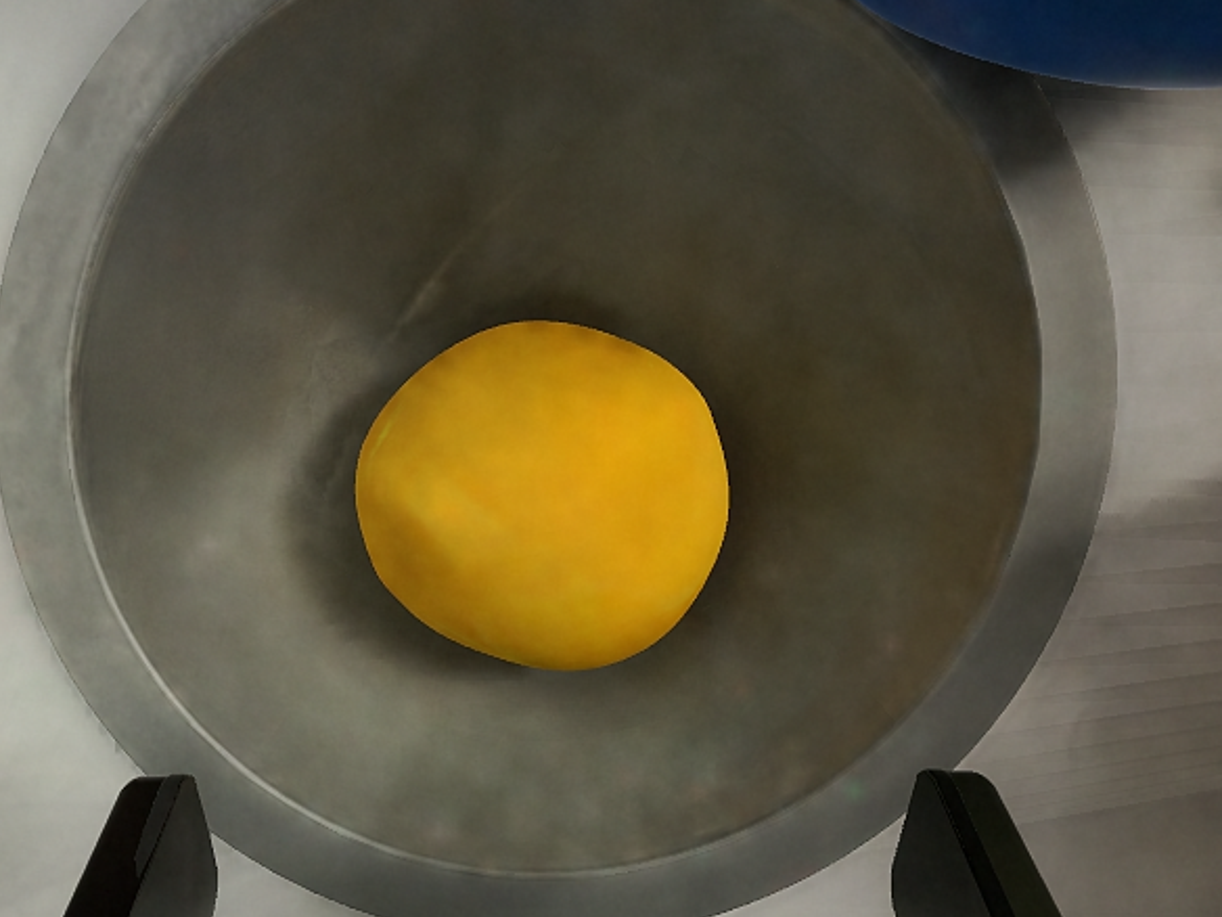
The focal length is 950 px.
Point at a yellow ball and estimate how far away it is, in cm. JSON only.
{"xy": [553, 501], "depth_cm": 14.3}
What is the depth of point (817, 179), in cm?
16.4
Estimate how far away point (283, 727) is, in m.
0.160
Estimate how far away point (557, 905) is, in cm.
15.0
